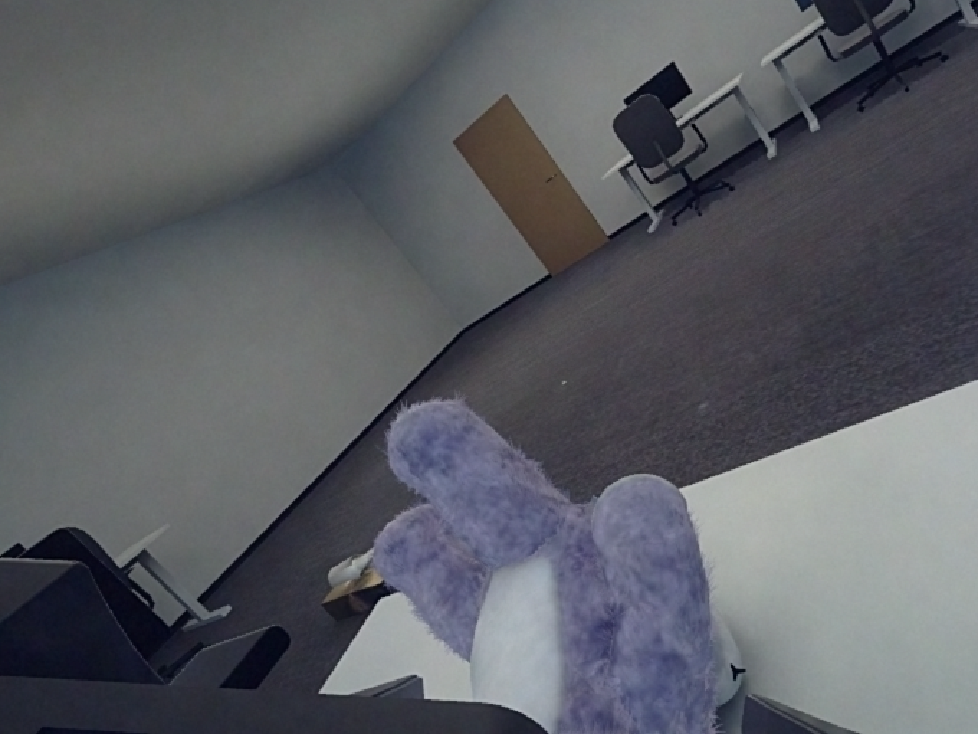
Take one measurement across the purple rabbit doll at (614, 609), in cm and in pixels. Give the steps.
Real size ≈ 19.8 cm
Edge pixels: (394, 515), (742, 664)
Size in pixels = √((742 - 394)² + (664 - 515)²) = 379 px
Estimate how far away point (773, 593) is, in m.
0.32
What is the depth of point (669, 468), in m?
2.02
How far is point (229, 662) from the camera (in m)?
1.55
